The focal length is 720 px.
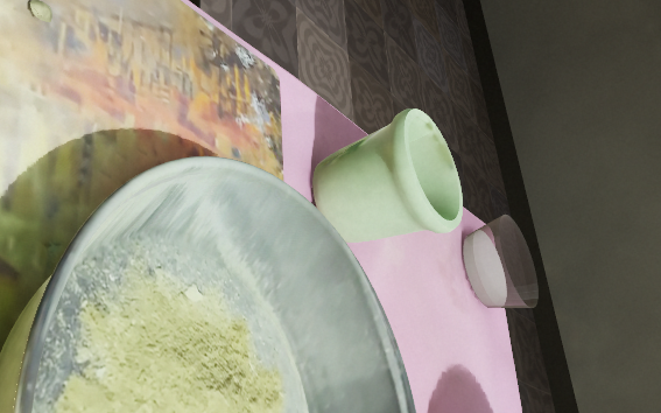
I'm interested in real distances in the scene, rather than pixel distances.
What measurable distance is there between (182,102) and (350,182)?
0.12 m

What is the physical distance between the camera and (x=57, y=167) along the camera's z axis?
281 mm

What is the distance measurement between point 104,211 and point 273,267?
0.14 metres

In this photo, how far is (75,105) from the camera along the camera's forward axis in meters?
0.30

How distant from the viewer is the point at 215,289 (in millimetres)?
336

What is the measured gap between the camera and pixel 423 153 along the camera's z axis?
46.6 centimetres

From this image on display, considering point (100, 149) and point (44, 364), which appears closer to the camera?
point (44, 364)

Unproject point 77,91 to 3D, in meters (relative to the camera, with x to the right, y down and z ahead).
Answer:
(-0.108, -0.049, 0.301)

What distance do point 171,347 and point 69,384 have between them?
5.0cm

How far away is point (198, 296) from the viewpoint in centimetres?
32.5

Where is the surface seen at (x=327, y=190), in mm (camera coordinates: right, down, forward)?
(-2, -10, 438)

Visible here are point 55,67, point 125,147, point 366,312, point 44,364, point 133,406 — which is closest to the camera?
point 44,364

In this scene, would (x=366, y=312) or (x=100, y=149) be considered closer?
(x=100, y=149)

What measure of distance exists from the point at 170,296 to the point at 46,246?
61mm

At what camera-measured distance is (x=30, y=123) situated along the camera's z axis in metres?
0.28

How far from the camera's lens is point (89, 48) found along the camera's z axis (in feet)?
1.03

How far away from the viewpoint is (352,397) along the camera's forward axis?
14.62 inches
